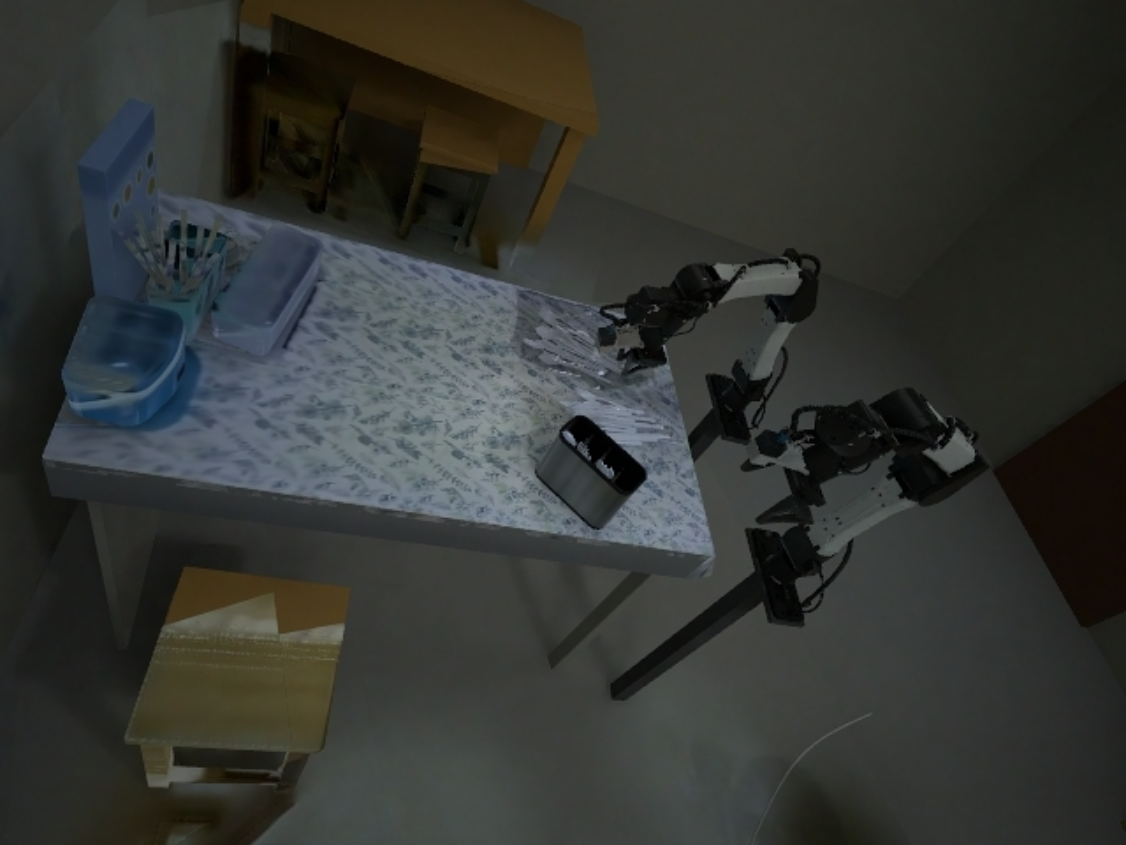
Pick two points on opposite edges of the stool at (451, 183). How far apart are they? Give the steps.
Real size ≈ 45.0 cm
Edge pixels: (440, 232), (466, 119)
Apparent size = sqrt((466 - 440)^2 + (232 - 119)^2) = 116 px
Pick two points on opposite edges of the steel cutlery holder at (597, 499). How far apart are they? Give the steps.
Real size ≈ 17.2 cm
Edge pixels: (553, 440), (624, 503)
Apparent size = sqrt((624 - 553)^2 + (503 - 440)^2) = 95 px
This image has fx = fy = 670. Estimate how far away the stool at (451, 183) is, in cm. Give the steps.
Distance from the camera = focal length * real size / apparent size = 670 * 45.0 / 116 = 259.9 cm
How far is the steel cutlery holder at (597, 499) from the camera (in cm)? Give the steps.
Distance from the camera = focal length * real size / apparent size = 670 * 17.2 / 95 = 121.3 cm
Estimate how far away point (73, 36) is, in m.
1.11
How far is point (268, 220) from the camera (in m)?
1.46
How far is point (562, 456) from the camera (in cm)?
123.4
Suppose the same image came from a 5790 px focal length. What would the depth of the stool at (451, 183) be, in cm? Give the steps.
Distance from the camera = focal length * real size / apparent size = 5790 * 45.0 / 116 = 2246.1 cm
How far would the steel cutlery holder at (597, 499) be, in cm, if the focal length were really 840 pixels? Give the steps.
Distance from the camera = focal length * real size / apparent size = 840 * 17.2 / 95 = 152.1 cm
